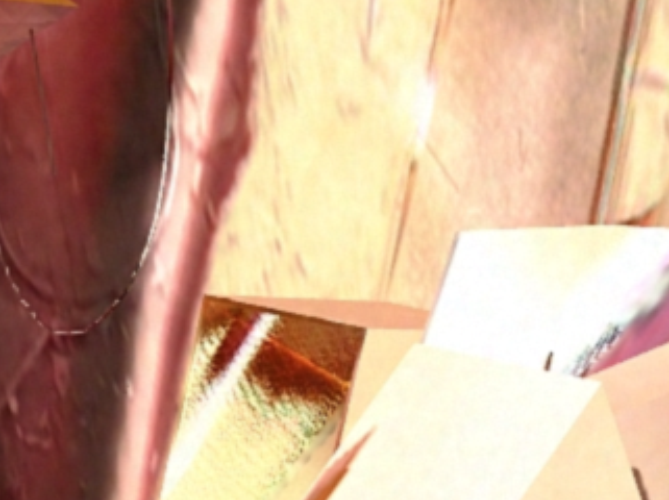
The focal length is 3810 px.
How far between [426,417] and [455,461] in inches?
3.13

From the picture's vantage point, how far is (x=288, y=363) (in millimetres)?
4183

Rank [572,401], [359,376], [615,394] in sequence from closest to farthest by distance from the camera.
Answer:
[572,401], [615,394], [359,376]

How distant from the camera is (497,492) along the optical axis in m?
3.273

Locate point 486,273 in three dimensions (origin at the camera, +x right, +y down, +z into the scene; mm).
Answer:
(150, 24, 3744)

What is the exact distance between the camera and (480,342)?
3.746 m

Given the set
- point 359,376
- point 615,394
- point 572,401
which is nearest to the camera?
point 572,401

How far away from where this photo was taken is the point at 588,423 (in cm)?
328.7

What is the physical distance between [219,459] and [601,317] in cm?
60.1

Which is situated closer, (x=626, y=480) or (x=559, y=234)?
(x=626, y=480)

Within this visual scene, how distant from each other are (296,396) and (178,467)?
0.176 metres

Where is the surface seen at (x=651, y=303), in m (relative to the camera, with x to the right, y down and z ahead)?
(0.312, 0.052, 3.741)

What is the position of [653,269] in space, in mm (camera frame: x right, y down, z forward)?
(310, 19, 3702)

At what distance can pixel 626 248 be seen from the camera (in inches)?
143.76

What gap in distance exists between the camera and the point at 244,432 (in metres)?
4.160

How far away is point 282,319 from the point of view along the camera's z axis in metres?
4.163

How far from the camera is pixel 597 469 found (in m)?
3.308

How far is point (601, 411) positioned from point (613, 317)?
1.430ft

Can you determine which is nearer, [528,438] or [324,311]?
[528,438]

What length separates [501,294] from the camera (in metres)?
3.725

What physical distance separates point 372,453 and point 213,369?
71.5cm

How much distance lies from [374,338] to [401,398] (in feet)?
1.520

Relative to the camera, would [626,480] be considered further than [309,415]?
No
